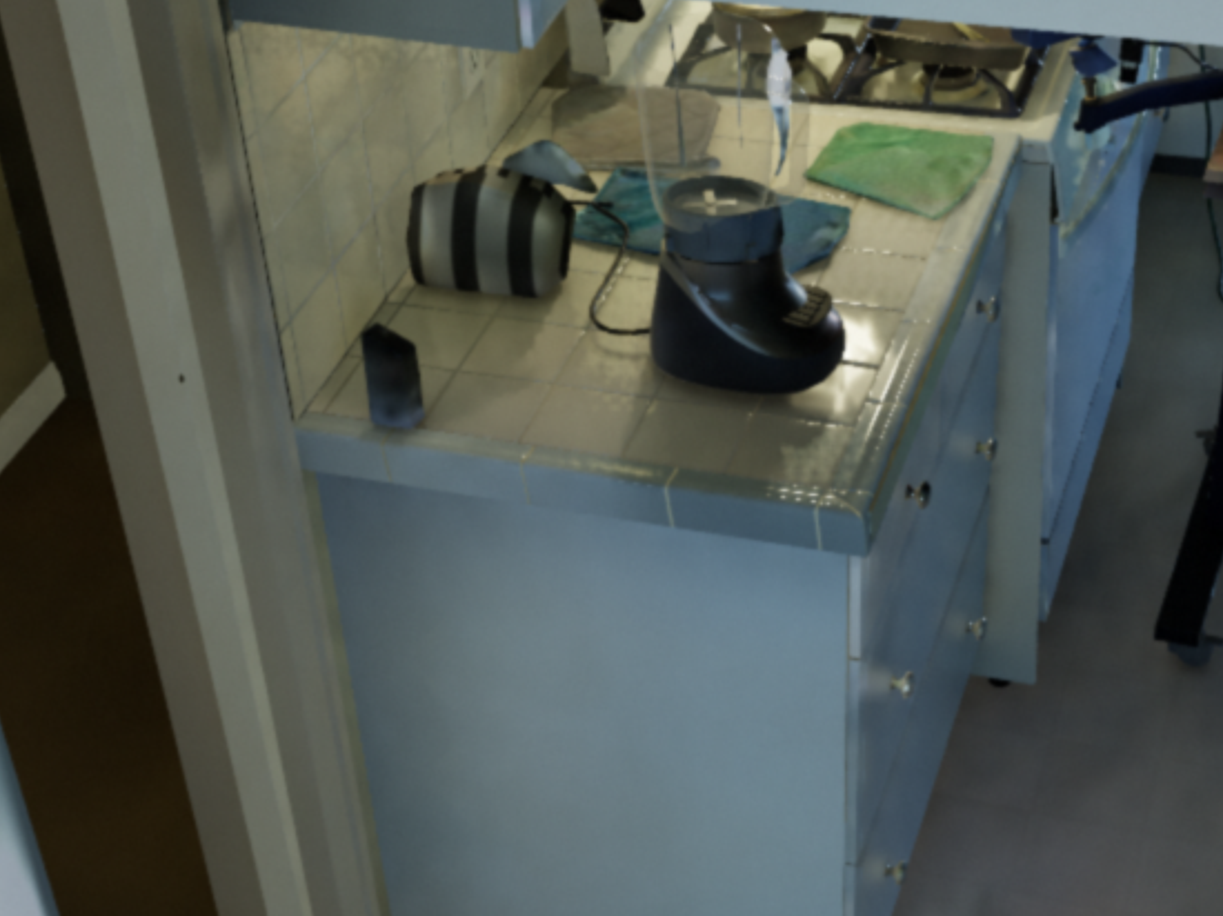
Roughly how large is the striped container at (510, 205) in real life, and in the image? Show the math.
Actual size ≈ 18.1 cm
Edge pixels: (411, 206), (573, 222)
Apparent size = √((573 - 411)² + (222 - 206)²) = 163 px
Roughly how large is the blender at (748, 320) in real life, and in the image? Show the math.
Actual size ≈ 20.4 cm
Edge pixels: (652, 313), (844, 328)
Apparent size = √((844 - 652)² + (328 - 313)²) = 193 px
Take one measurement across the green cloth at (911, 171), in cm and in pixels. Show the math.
Actual size ≈ 19.7 cm
Edge pixels: (814, 160), (977, 179)
Apparent size = √((977 - 814)² + (179 - 160)²) = 164 px
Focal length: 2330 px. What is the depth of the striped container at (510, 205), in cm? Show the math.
Distance = focal length × actual size / apparent size = 2330 × 18.1 / 163 = 258.7 cm
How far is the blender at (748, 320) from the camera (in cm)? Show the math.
Distance = focal length × actual size / apparent size = 2330 × 20.4 / 193 = 246.3 cm
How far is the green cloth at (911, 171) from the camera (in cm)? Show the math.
Distance = focal length × actual size / apparent size = 2330 × 19.7 / 164 = 279.9 cm
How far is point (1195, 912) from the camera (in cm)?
305.9
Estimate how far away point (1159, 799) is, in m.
3.220
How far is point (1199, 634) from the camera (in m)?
3.327
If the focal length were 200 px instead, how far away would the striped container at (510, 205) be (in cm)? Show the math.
Distance = focal length × actual size / apparent size = 200 × 18.1 / 163 = 22.2 cm
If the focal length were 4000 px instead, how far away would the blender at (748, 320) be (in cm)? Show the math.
Distance = focal length × actual size / apparent size = 4000 × 20.4 / 193 = 422.8 cm
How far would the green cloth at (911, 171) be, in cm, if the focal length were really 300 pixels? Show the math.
Distance = focal length × actual size / apparent size = 300 × 19.7 / 164 = 36.0 cm
